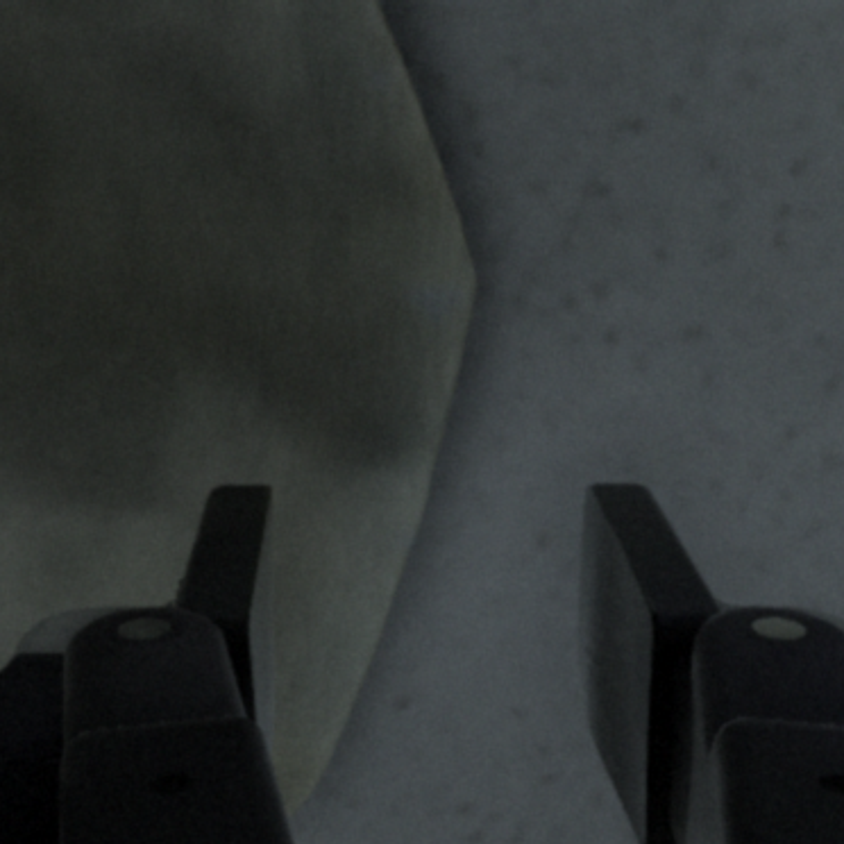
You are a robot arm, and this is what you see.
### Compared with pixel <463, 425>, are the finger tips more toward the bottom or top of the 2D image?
bottom

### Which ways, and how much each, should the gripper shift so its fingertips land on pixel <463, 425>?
0.6 centimeters right, 0.7 centimeters up, 3.4 centimeters forward

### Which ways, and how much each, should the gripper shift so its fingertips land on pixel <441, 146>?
0.2 centimeters right, 4.3 centimeters up, 3.3 centimeters forward

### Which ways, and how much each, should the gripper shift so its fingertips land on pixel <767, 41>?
4.2 centimeters right, 5.6 centimeters up, 3.3 centimeters forward

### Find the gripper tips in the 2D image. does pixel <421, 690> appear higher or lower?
lower

